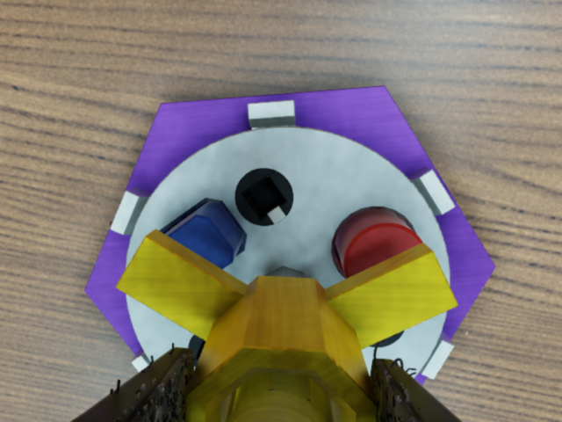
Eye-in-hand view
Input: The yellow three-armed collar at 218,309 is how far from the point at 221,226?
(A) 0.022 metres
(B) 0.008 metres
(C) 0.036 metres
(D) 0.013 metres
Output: (C) 0.036 metres
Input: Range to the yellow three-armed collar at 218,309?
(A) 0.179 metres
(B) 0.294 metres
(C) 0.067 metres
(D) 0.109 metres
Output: (D) 0.109 metres
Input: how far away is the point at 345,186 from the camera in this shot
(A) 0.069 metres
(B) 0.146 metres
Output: (B) 0.146 metres
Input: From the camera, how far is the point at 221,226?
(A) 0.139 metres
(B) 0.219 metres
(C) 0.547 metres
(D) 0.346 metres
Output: (A) 0.139 metres
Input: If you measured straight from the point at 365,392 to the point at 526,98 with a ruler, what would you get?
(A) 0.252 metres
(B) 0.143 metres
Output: (B) 0.143 metres
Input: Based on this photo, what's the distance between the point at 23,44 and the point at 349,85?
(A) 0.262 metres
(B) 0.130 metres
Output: (B) 0.130 metres
